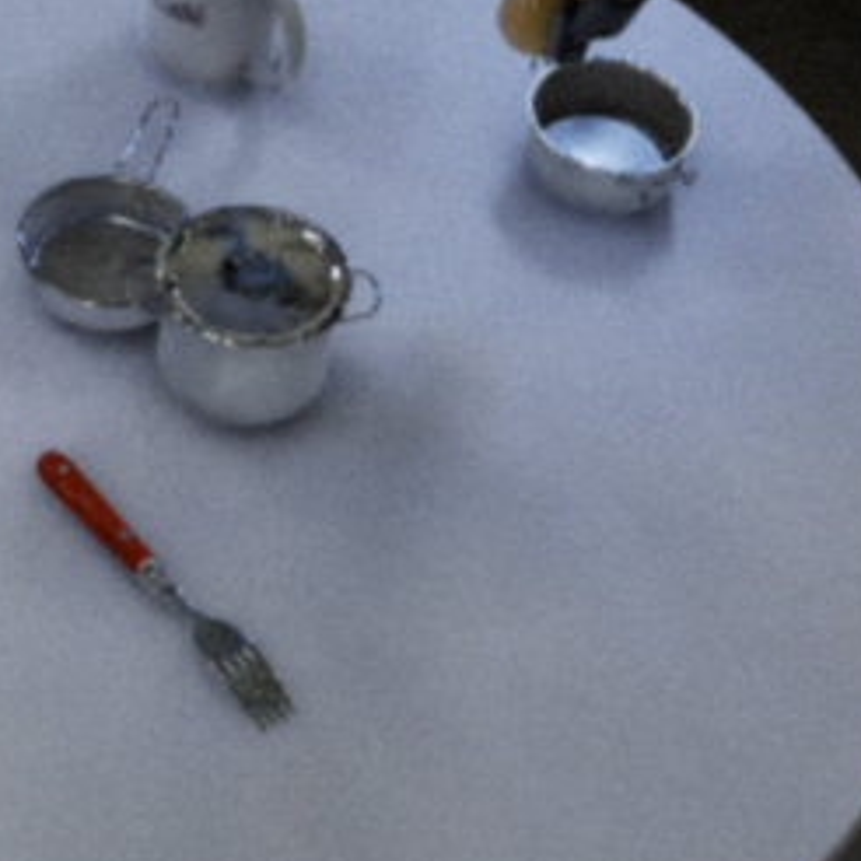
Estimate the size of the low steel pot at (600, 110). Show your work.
Real size: about 9.6 cm
Edge pixels: (529, 134), (696, 134)
Apparent size = 696 - 529 = 167 px
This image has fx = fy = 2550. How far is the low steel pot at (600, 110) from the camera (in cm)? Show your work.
Distance = focal length * real size / apparent size = 2550 * 9.6 / 167 = 146.6 cm
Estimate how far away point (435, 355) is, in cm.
138.1
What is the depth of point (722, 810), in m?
1.23
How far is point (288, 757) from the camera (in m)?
1.22
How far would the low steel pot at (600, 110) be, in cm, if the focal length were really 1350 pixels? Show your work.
Distance = focal length * real size / apparent size = 1350 * 9.6 / 167 = 77.6 cm
